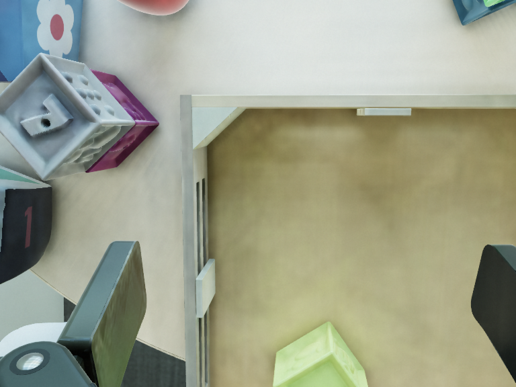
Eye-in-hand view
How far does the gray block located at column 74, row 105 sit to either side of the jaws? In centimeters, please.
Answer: left by 12 centimeters
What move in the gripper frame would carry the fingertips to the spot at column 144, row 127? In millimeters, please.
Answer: left by 104 millimeters, then down by 44 millimeters, then forward by 249 millimeters
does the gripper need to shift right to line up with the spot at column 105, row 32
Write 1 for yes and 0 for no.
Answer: 0
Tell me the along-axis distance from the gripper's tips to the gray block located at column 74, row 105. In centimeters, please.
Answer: around 16 centimeters
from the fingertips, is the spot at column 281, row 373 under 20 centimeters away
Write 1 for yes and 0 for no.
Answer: 0
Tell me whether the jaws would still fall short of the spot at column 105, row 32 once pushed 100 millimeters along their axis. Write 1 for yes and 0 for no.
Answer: 1
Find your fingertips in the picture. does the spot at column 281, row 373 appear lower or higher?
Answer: lower
